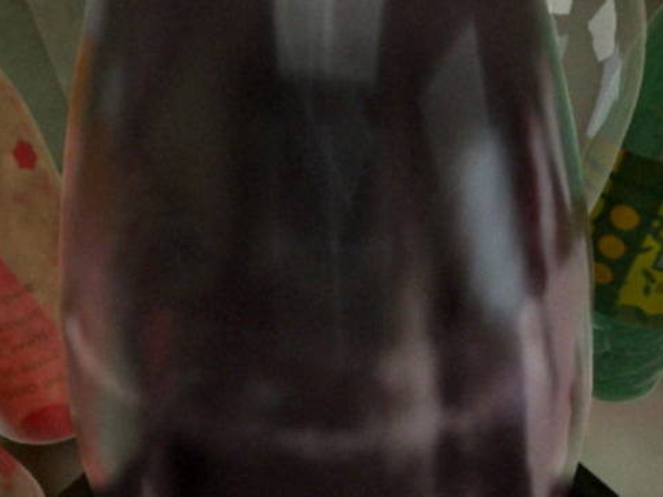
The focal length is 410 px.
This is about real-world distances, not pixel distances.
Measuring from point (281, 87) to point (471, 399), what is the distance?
0.84 inches

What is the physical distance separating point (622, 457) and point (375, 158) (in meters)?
0.221

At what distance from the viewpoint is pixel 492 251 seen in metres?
0.023

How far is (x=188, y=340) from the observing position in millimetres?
24

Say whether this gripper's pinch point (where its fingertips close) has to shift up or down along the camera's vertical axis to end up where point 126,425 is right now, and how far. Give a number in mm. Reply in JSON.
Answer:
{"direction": "up", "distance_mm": 37}

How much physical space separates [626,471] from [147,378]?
0.713 ft

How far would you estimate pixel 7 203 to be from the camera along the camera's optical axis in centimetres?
13.6

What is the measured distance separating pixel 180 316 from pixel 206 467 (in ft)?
0.034

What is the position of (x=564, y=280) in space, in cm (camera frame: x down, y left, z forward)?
(0.2, -1.6, 2.8)

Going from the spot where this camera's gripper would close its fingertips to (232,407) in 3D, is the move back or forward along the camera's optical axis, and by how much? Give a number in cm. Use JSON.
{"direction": "back", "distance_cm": 7.0}

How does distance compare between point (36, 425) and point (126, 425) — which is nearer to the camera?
point (126, 425)

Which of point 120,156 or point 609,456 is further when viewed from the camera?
point 609,456

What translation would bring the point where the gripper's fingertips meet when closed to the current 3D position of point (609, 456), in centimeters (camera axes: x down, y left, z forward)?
(4.2, -12.1, 8.1)

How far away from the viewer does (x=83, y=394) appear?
0.032m

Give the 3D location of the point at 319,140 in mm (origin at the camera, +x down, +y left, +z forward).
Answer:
(-5, 1, 20)

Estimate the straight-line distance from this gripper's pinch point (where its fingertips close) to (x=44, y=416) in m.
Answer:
0.146

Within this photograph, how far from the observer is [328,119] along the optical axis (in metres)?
0.020

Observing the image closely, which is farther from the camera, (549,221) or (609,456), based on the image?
(609,456)

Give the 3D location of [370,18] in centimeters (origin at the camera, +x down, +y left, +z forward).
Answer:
(-1.1, -0.2, 2.0)

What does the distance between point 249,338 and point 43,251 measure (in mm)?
160

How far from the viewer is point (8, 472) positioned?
0.472 ft

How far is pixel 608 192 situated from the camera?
148mm

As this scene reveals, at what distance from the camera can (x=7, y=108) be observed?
0.442 feet

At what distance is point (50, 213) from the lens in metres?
0.151
